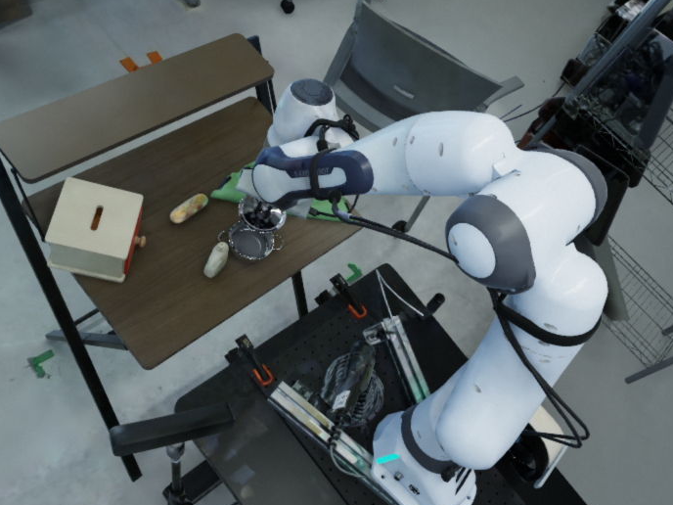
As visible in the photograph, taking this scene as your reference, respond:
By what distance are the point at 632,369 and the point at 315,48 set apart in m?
1.845

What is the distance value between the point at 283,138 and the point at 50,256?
0.554 meters

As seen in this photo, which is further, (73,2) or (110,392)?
(73,2)

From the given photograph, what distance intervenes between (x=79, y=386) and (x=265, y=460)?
884 mm

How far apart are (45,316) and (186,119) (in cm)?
90.8

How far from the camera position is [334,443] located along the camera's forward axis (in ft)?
4.018

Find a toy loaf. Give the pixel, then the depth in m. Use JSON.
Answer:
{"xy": [184, 208], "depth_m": 1.424}

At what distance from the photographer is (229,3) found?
9.268 feet

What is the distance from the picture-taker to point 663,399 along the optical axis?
8.342 ft

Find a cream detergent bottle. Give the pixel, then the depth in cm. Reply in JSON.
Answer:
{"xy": [211, 271], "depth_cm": 136.5}

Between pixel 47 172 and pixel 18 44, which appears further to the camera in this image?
pixel 18 44

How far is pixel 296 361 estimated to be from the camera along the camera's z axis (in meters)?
1.342

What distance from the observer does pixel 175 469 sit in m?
1.014

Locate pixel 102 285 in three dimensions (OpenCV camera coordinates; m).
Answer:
(-0.468, 0.065, 1.307)

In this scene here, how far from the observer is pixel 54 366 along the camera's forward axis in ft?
6.183

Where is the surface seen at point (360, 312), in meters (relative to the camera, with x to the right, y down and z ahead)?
(0.052, 0.131, 1.431)

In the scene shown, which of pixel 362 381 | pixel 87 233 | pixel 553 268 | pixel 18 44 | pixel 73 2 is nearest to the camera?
pixel 553 268

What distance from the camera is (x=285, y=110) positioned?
3.447 feet

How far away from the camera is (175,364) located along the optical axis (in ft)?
6.564

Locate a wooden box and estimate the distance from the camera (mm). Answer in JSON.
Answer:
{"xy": [96, 256], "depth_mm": 1248}

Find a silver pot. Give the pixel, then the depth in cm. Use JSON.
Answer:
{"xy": [239, 241], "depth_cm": 145.4}
